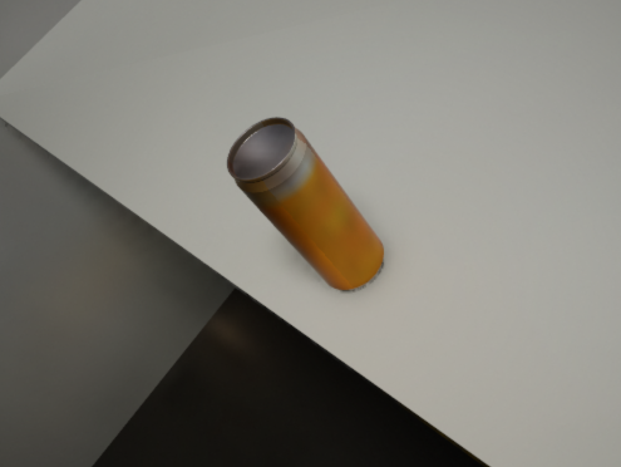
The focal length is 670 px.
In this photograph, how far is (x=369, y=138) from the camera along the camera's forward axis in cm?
58.3

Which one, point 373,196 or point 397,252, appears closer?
point 397,252

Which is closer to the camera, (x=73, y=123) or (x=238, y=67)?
(x=238, y=67)

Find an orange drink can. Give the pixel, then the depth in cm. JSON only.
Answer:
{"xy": [316, 220], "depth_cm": 43.3}

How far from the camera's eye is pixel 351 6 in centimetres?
71.0

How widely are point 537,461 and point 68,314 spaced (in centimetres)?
114.7

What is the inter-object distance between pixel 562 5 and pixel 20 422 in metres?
1.264

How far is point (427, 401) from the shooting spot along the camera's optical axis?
0.422 meters

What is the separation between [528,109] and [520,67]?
50mm

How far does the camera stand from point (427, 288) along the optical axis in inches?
18.46

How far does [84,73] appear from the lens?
36.85 inches

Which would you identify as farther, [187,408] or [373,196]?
[187,408]

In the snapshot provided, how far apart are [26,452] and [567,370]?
129.7 cm

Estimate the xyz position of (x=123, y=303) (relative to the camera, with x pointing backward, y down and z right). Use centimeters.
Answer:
(-141.7, 14.8, -39.7)

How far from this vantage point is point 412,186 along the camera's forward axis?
0.528 meters

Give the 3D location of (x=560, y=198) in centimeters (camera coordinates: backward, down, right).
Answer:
(-45.8, -2.4, 17.1)

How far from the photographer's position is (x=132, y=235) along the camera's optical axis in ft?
4.509

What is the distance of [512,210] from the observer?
0.471 metres
